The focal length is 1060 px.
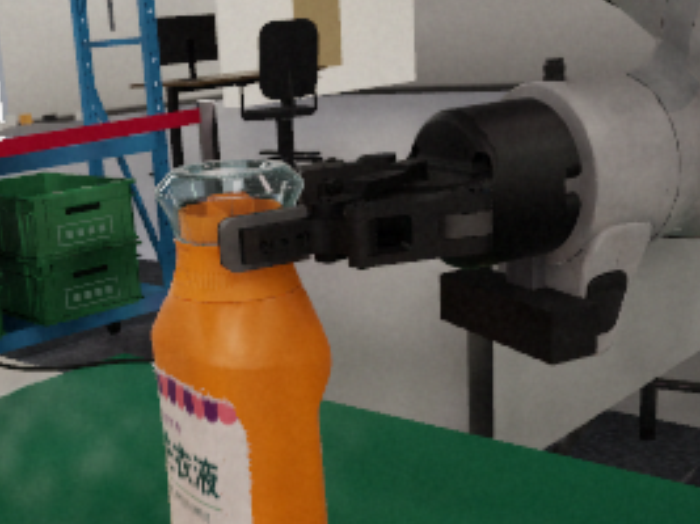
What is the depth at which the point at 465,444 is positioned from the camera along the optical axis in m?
0.90

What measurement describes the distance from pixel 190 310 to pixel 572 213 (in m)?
0.18

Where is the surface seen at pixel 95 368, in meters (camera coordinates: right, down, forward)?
(-0.283, 0.118, 1.151)

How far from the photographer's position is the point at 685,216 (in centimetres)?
53.2

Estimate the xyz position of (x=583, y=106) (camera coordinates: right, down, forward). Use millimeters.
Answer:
(102, -69, 496)

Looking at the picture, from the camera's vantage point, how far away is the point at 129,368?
45.09 inches

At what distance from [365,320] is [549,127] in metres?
1.36

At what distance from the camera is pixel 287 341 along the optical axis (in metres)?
0.44

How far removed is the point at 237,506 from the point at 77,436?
0.55m

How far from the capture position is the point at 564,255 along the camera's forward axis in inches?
20.27

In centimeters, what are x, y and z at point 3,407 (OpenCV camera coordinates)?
(-35.0, 14.7, 103.3)

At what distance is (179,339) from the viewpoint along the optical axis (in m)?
0.44

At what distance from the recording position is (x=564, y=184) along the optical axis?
0.49 m

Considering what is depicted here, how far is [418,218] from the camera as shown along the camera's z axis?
42.5cm

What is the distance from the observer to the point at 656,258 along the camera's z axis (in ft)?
7.38
